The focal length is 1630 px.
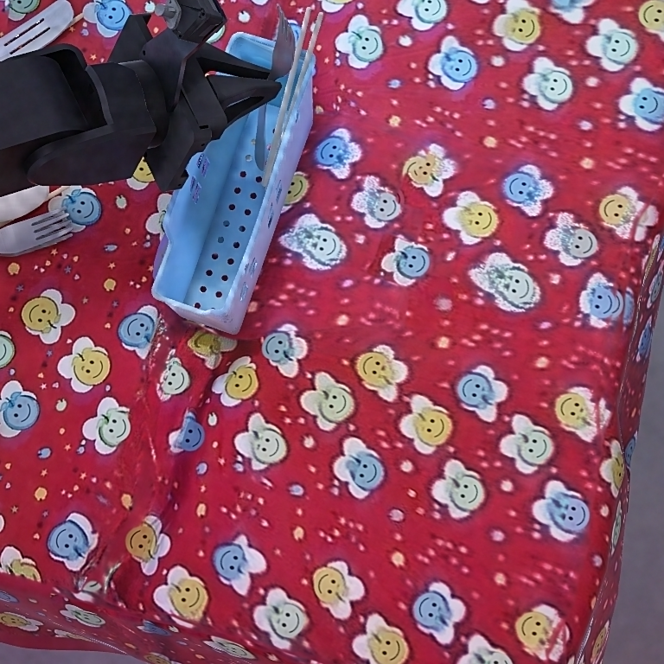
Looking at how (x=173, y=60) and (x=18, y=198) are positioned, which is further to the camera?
(x=18, y=198)

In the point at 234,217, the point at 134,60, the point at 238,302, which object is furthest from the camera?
the point at 234,217

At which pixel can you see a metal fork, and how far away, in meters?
[285, 54], 1.088 meters

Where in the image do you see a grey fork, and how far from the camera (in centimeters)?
(10, 234), 125.4 centimeters

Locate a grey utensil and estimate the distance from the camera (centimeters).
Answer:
(53,17), 129.2 centimeters

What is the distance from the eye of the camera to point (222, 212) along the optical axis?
4.200 ft

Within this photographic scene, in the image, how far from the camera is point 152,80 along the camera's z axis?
103.8 cm

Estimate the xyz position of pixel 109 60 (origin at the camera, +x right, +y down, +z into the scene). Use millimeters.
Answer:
(-149, -181, 1093)

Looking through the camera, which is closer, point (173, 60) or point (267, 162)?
point (173, 60)

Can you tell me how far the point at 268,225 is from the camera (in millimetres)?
1232

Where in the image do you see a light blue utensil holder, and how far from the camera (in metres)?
[181,274], 1.231 metres

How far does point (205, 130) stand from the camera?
1.03 metres

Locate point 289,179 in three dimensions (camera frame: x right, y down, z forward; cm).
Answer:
(-3.3, -11.8, 126.4)

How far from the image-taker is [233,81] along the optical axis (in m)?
1.07

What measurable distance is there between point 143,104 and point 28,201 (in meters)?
0.26

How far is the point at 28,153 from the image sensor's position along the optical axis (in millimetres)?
992

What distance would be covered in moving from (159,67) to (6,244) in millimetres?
277

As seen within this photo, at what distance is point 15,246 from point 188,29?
0.33 metres

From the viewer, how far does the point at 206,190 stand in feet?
4.05

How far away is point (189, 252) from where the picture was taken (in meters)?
1.24
